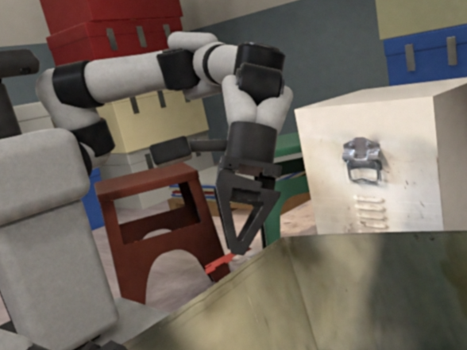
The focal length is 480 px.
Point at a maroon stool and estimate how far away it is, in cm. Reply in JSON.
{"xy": [187, 232], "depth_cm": 141.5}
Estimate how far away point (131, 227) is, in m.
1.59
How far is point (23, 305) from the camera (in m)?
0.85
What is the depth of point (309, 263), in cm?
105.3
